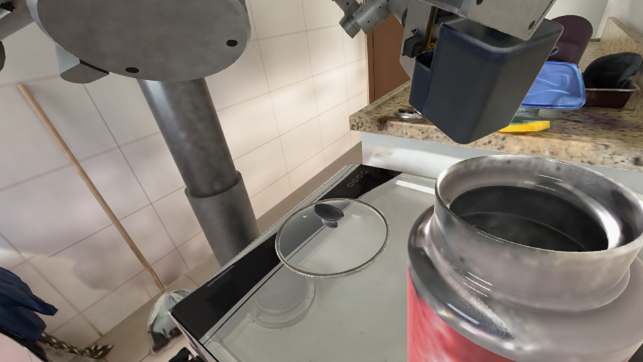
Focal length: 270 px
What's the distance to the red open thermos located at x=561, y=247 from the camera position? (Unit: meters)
0.136 m
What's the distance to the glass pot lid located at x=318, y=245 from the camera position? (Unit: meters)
0.434 m
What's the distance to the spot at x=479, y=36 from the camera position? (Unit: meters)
0.267 m
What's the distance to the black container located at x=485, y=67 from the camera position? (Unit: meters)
0.266 m
